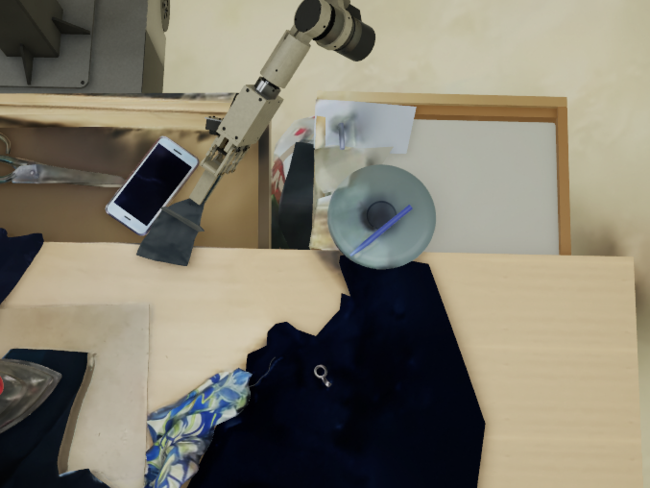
The distance separating the metal scissors at pixel (44,175) and the blue patterned cloth at pixel (207,407) is roughly 1.6 ft.
From the viewpoint of this photo, the white paper sheet at pixel (367,129) is 5.1 ft away.
The camera is separated from the metal scissors at pixel (44,175) by 5.2 ft.
Looking through the camera, the blue patterned cloth at pixel (207,407) is about 4.6 ft away.
